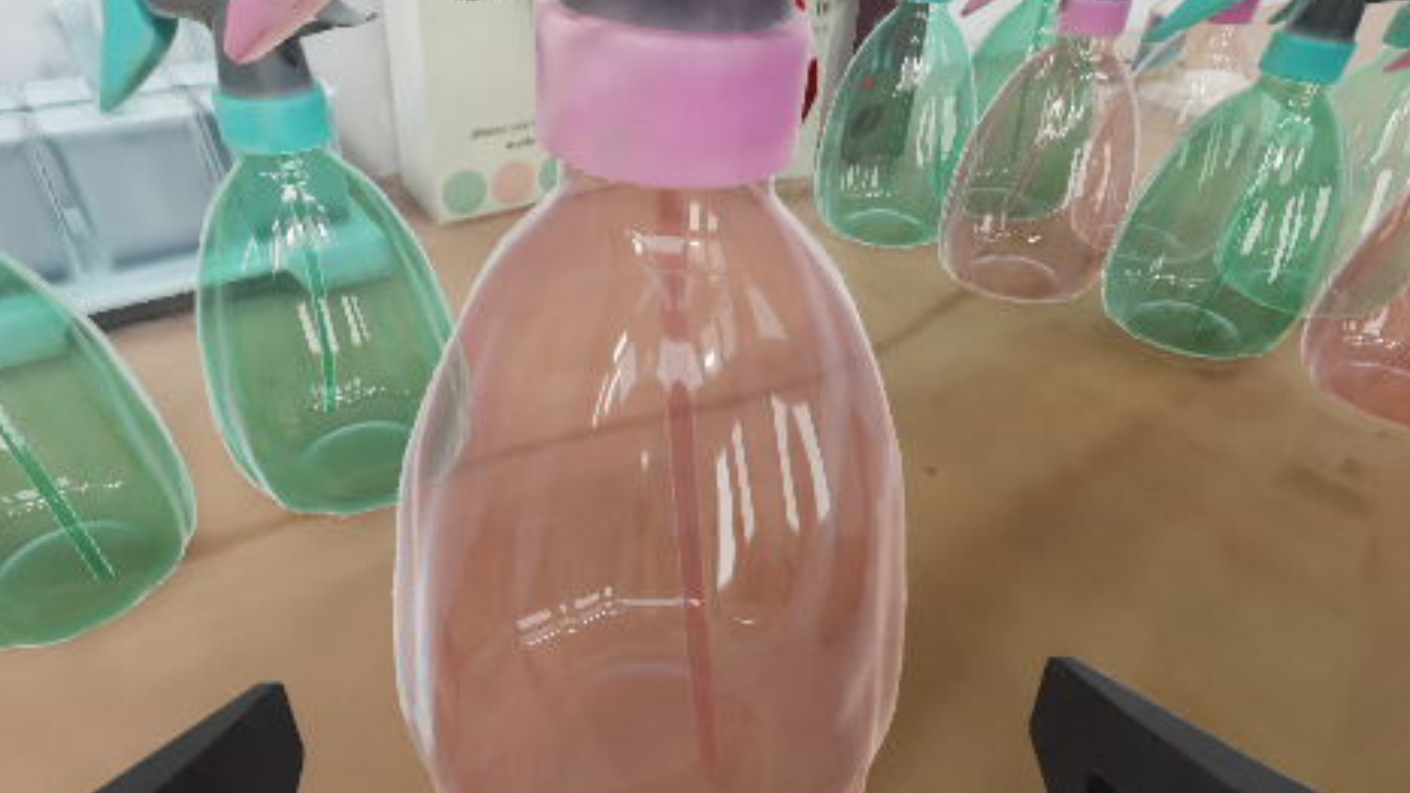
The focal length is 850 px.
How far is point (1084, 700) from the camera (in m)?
0.102
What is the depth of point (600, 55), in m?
0.083
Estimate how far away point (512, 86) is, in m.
0.474
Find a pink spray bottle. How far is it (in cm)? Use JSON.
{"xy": [552, 522], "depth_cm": 9.8}
